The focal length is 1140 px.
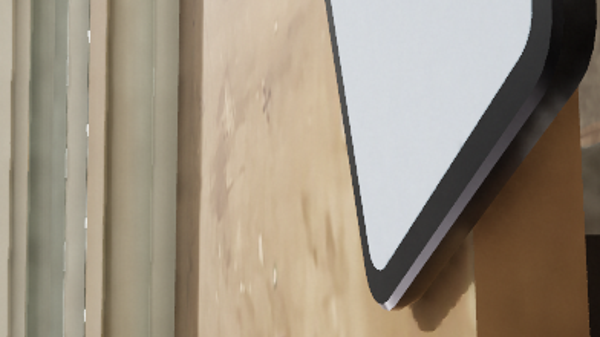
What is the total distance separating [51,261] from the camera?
1.650ft

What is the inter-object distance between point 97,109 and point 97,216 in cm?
4.5

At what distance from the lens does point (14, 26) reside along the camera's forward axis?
1.563 feet

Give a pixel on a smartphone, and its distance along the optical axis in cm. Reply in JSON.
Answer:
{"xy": [472, 52], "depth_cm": 15.1}

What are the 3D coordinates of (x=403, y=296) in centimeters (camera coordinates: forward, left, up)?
(18.3, -1.7, -2.0)

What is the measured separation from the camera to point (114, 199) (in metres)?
0.50

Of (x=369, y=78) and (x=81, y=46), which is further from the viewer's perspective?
(x=81, y=46)

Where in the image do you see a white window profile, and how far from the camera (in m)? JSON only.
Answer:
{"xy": [32, 104], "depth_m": 0.500}

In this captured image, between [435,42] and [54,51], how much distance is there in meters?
0.36

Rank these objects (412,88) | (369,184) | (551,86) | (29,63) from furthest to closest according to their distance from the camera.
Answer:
(29,63) → (369,184) → (412,88) → (551,86)

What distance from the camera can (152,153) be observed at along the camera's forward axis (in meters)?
0.50

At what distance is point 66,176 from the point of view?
48.8 cm

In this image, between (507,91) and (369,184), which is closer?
(507,91)

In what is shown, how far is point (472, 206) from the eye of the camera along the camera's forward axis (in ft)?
0.51

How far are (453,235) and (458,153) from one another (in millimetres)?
14

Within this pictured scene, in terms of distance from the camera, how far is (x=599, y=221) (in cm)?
158.3

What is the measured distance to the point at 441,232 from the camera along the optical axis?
0.539ft

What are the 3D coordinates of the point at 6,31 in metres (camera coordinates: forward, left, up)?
(0.470, 0.121, 0.057)

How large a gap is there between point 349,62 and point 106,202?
11.97 inches
